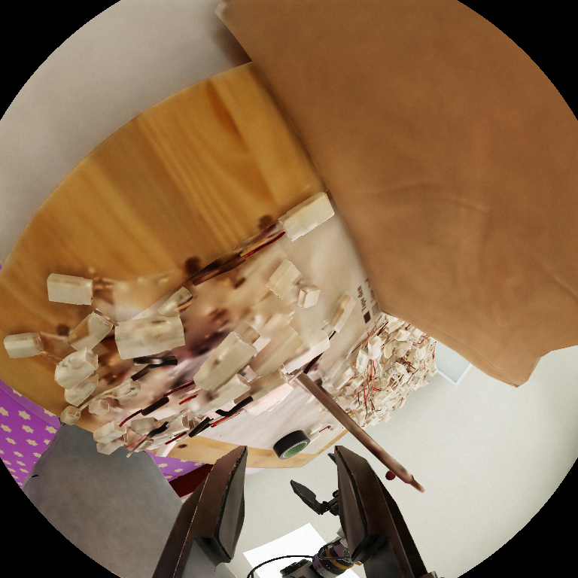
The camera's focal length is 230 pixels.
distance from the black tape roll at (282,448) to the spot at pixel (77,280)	30.1 cm.
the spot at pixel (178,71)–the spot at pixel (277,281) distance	13.2 cm.
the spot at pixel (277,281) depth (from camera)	12.5 cm.
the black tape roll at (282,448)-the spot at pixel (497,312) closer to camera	The spot at pixel (497,312).
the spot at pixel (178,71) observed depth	7.2 cm.
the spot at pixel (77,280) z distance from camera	7.2 cm.
